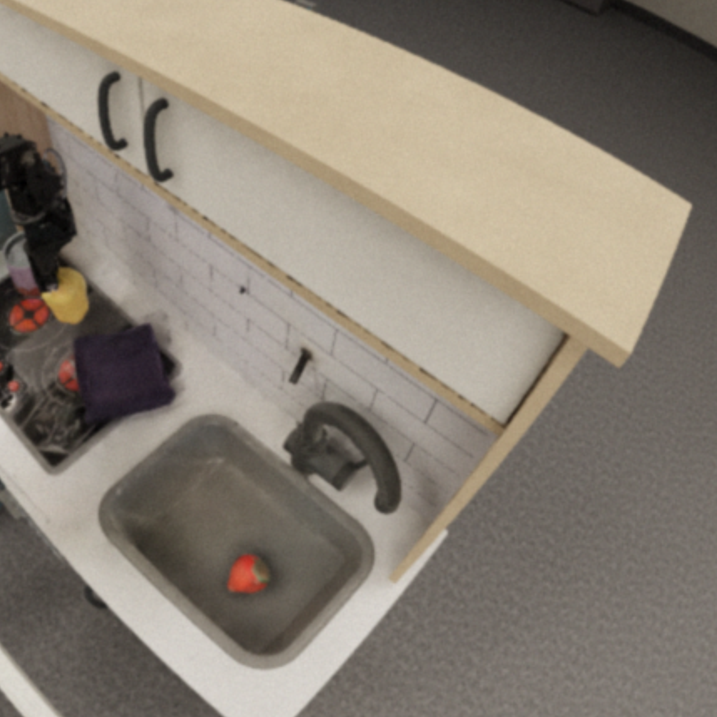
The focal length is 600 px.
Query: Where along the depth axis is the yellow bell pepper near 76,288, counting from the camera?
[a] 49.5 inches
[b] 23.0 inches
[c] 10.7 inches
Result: b
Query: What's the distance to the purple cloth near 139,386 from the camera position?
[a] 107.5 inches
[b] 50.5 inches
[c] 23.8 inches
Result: c
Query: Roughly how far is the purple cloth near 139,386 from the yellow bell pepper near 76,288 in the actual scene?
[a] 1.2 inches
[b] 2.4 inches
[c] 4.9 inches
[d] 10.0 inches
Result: c
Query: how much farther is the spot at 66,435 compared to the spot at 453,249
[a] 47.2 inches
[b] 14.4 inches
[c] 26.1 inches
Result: b
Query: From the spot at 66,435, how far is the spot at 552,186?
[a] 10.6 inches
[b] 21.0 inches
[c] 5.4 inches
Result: b
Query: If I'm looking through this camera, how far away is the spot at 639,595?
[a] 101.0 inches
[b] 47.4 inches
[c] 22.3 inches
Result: b
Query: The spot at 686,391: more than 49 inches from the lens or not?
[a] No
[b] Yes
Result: b
